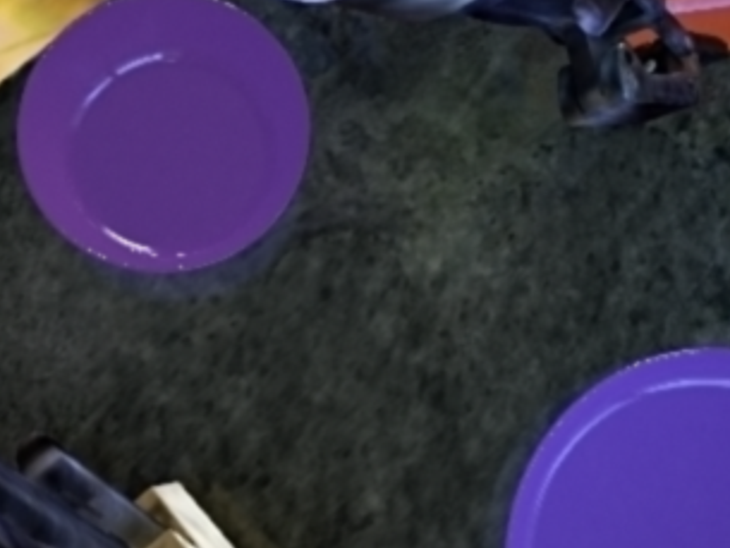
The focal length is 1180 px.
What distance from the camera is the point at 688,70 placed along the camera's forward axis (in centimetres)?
47.0

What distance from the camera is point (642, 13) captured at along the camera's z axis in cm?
44.7

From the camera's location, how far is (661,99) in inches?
17.12

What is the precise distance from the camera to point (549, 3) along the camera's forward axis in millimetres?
402

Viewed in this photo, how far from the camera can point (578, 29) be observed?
0.427m

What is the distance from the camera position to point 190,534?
1.258ft
